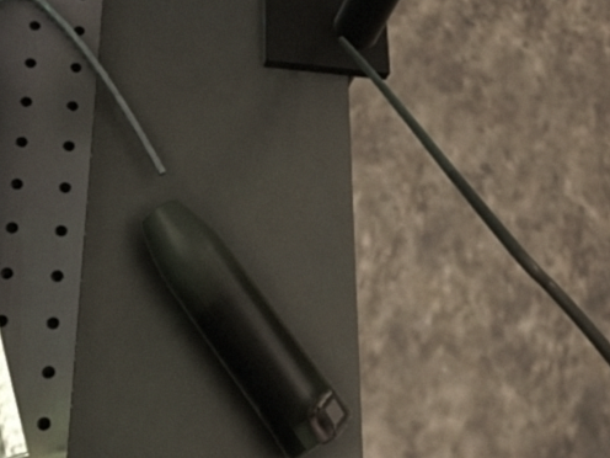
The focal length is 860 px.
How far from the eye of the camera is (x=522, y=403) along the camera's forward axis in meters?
1.381

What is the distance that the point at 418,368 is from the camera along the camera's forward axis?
1.359 meters

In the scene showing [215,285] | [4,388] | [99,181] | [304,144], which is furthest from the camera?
[304,144]

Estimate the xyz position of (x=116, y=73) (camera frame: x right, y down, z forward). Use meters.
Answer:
(-0.114, -0.094, 0.518)

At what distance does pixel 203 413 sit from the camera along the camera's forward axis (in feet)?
1.509

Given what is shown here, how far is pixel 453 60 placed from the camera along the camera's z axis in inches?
62.95

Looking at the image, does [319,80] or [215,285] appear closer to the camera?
[215,285]

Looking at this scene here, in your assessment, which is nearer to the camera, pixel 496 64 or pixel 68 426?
pixel 68 426

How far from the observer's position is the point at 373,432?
1.304 meters

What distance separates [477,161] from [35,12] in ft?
3.699

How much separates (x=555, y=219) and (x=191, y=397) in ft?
3.868

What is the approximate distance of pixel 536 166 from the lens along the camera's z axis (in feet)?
5.107

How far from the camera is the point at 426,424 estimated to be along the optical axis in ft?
4.361

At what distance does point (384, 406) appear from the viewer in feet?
4.339

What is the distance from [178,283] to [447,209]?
1074 millimetres

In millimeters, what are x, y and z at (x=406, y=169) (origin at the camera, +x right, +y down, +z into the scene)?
(174, -103, 1488)

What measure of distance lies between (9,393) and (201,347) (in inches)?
4.25
